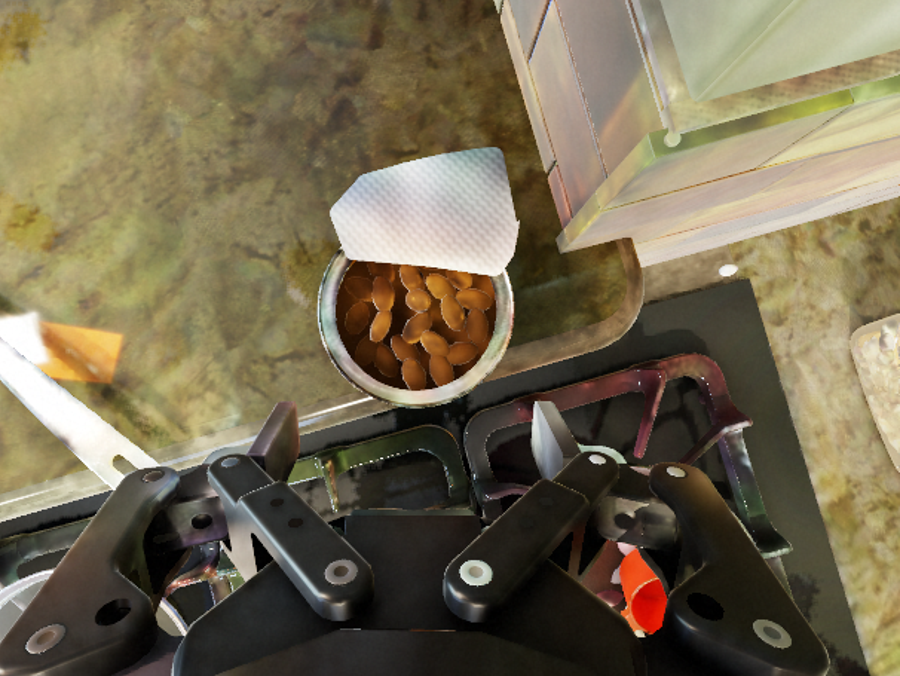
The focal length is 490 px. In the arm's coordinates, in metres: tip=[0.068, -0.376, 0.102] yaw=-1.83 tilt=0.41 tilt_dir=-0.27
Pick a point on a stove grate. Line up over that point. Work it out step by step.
Stove grate: at (762, 528)
Spot straight below the gripper: (417, 406)
Error right in the image ~ 0.282 m
Error up in the image ~ -0.110 m
Image right, in the arm's axes = (cos(yaw), sin(yaw)) = (cos(-1.83), sin(-1.83)) = (-0.256, -0.967)
Image up, in the arm's axes = (-sin(yaw), cos(yaw)) = (0.967, -0.256)
Move = error right * image right + error up * image up = 0.282 * (-0.256, -0.967) + (-0.110) * (0.967, -0.256) = (-0.179, -0.245) m
Goal = tip + move = (0.068, -0.376) + (-0.179, -0.245) = (-0.111, -0.621) m
Distance to move = sqrt((-0.179)**2 + (-0.245)**2) = 0.303 m
Lined up to begin with (within 0.02 m)? 0.303 >= 0.02, so no
